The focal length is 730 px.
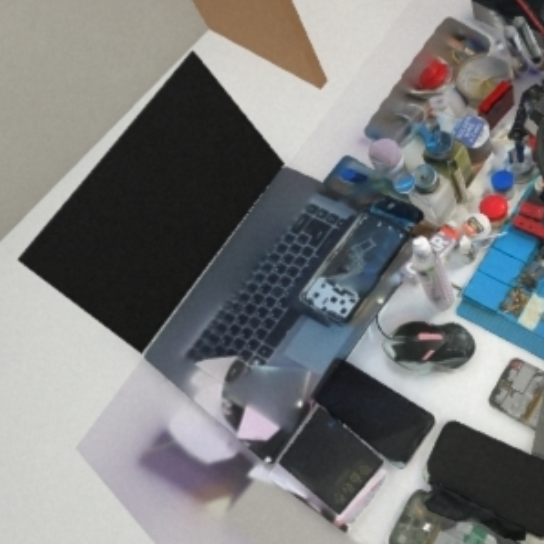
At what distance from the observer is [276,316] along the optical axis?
3.423ft

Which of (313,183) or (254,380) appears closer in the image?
(254,380)

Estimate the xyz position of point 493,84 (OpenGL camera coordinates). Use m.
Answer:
(0.333, 0.281, -1.065)

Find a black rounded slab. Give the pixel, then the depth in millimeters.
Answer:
[499,490], 837 millimeters

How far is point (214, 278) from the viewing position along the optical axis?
1112mm

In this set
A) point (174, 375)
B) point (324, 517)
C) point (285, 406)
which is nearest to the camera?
point (324, 517)

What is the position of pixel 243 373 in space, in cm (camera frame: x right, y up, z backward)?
(-3.8, -13.9, -102.1)

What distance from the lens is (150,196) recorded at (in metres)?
1.03

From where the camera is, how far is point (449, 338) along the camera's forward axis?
912mm

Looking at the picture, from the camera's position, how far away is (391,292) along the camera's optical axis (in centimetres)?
100.4

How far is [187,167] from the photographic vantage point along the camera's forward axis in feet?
3.47

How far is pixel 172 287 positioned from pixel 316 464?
346 mm

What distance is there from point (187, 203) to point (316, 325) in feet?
0.86

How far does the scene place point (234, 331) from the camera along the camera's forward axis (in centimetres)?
105.7

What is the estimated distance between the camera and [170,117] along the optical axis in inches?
40.14

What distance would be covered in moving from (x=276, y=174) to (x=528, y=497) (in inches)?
23.63

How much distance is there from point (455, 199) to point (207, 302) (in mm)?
393

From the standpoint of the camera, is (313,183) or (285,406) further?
(313,183)

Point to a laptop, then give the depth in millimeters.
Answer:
[119,245], 1028 millimeters
